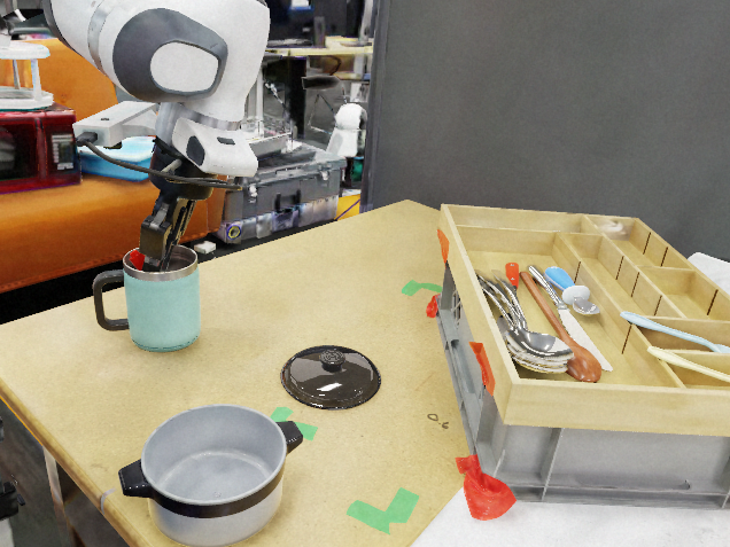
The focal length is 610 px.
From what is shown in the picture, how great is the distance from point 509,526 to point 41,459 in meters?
1.400

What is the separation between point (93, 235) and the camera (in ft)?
6.666

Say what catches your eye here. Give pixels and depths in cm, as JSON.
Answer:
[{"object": "metal knife", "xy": [584, 340], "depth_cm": 63.3}, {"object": "pot lid", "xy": [352, 383], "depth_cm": 71.3}, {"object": "blue handled utensil", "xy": [564, 283], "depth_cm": 72.5}, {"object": "yellow plastic utensil", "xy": [705, 370], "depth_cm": 54.7}, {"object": "metal spoon", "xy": [527, 348], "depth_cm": 59.5}, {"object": "grey pot", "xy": [218, 486], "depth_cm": 57.3}]

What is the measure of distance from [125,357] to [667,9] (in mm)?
961

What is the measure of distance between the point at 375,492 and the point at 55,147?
1.926 metres

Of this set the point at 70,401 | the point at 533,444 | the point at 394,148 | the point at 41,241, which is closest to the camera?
the point at 533,444

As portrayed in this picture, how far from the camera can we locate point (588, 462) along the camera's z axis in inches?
23.41

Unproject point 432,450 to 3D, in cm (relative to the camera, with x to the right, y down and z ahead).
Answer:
(7.2, 18.9, 64.9)

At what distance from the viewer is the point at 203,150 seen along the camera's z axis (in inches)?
24.56

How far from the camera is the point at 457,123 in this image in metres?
1.281

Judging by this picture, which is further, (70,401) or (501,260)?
(501,260)

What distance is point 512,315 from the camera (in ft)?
2.105

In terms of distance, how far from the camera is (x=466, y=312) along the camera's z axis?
68.2cm

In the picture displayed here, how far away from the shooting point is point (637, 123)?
1.042m

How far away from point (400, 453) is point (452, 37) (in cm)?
90.5

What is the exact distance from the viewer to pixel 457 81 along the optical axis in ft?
4.114

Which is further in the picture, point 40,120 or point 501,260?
point 40,120

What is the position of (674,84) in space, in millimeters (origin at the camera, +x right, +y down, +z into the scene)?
(503, -308, 988)
